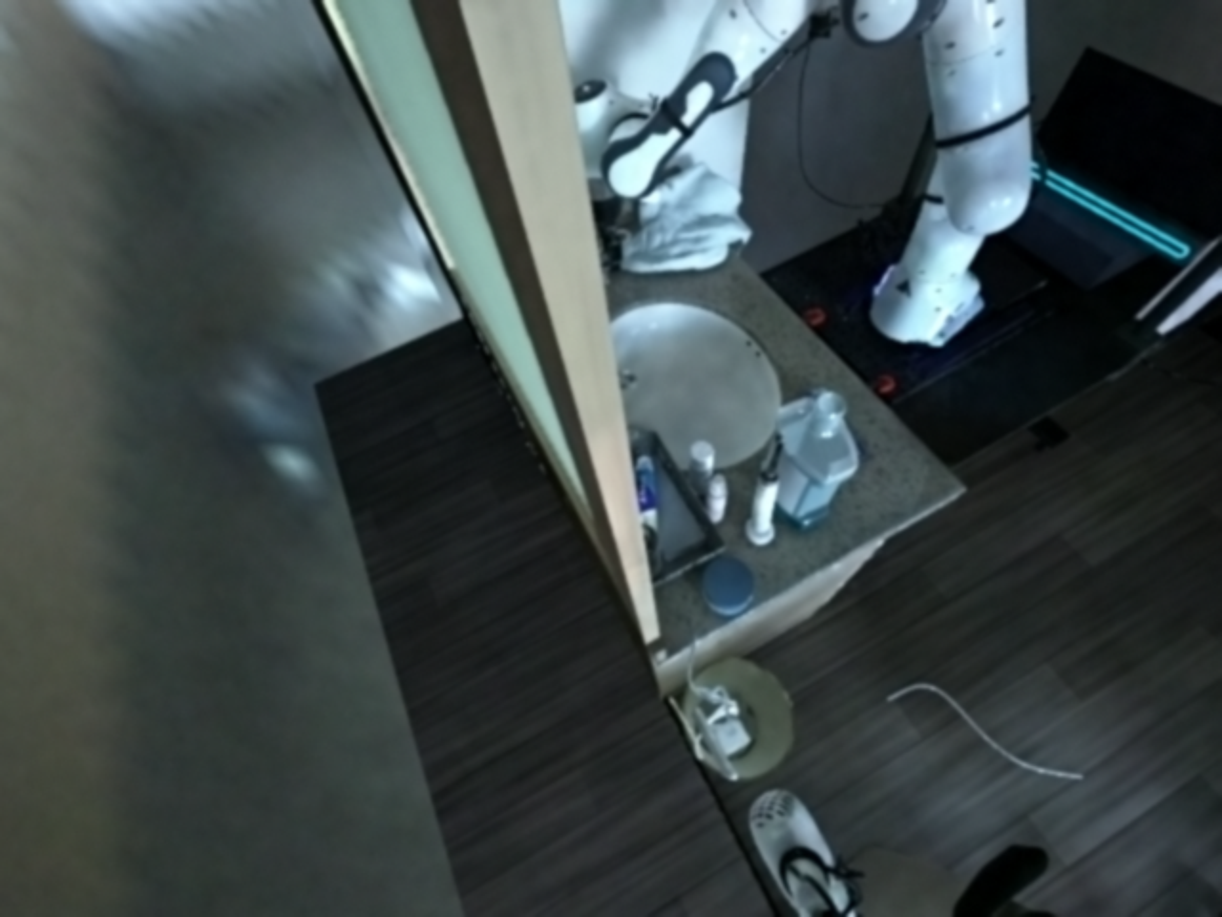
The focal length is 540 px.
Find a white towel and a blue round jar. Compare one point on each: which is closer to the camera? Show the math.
White towel: pixel (694, 201), depth: about 117.7 cm
Blue round jar: pixel (722, 579), depth: about 78.7 cm
Depths: 78.7 < 117.7
Closer: blue round jar
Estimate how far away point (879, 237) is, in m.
1.292
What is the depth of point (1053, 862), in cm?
133.9
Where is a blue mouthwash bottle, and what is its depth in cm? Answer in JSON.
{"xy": [831, 463], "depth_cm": 69.6}
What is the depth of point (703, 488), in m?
0.893
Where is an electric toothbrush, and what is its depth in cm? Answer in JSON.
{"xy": [758, 524], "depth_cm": 83.4}
